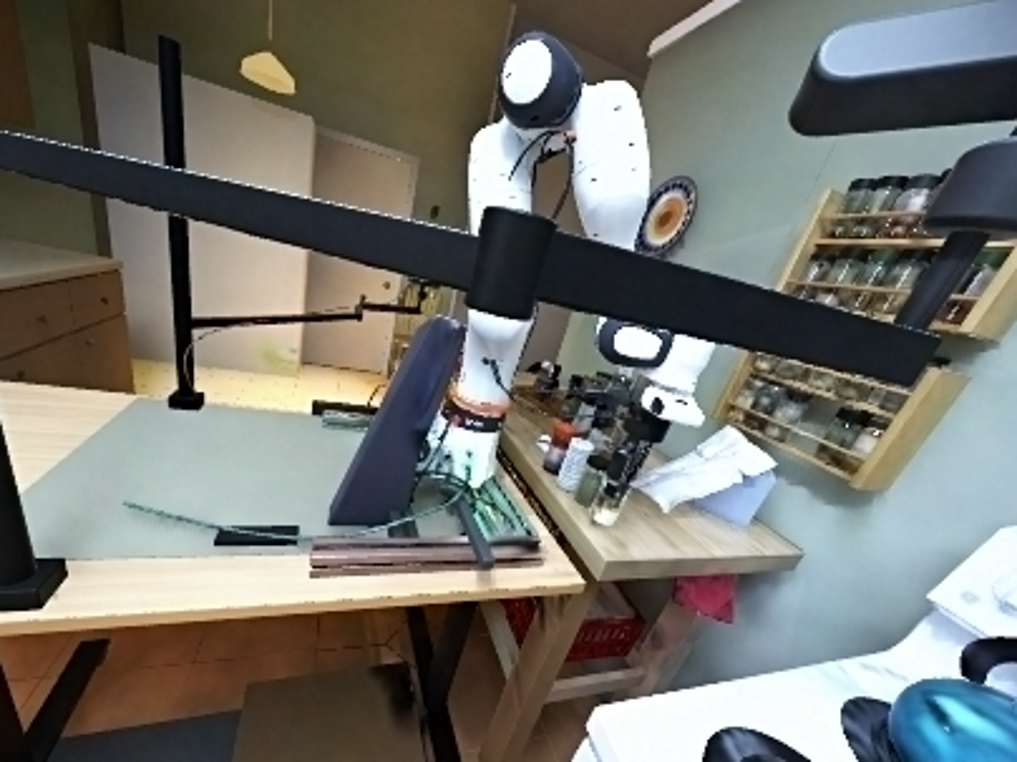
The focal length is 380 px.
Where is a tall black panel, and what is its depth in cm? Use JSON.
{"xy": [411, 418], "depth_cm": 59.1}
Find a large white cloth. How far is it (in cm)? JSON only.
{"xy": [675, 486], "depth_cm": 82.1}
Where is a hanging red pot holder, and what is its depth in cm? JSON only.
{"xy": [706, 589], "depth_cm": 77.0}
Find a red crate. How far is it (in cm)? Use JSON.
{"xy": [580, 652], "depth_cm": 110.4}
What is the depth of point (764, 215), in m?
0.987
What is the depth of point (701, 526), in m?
0.831
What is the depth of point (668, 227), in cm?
125.3
